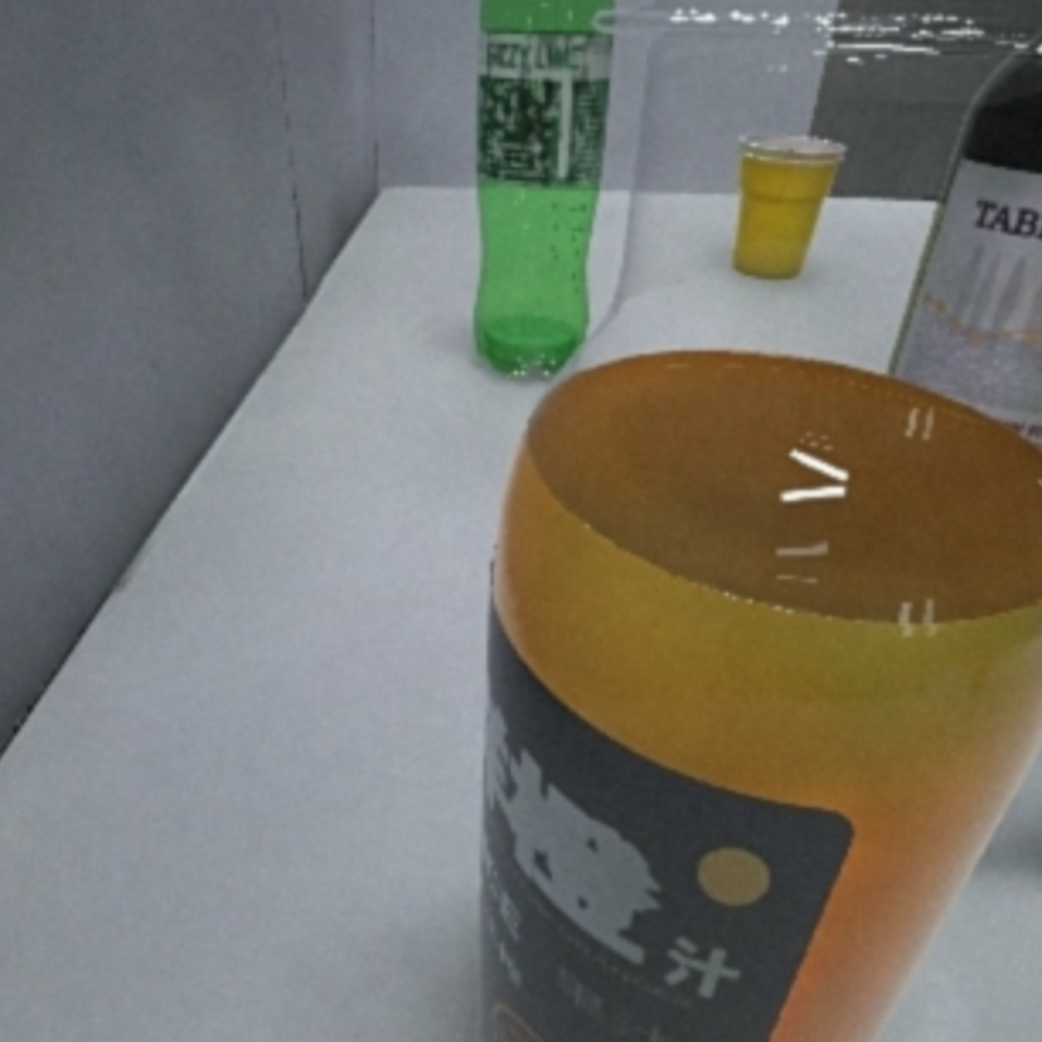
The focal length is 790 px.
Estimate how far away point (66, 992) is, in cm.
15.9
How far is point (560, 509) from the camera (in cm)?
6.3
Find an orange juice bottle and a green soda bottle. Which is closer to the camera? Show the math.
Orange juice bottle: at (771, 468), depth: about 5.3 cm
Green soda bottle: at (553, 93), depth: about 34.3 cm
Compare the depths: 5.3 < 34.3
Closer: orange juice bottle
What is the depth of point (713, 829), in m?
0.061
